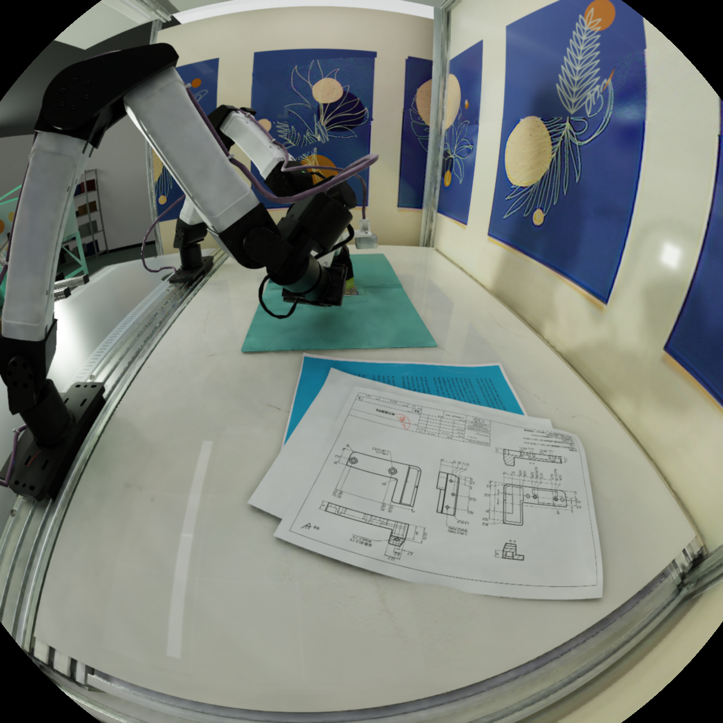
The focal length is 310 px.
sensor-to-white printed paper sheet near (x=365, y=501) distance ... 25.5cm
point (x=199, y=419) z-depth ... 32.5cm
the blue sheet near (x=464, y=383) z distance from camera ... 40.4cm
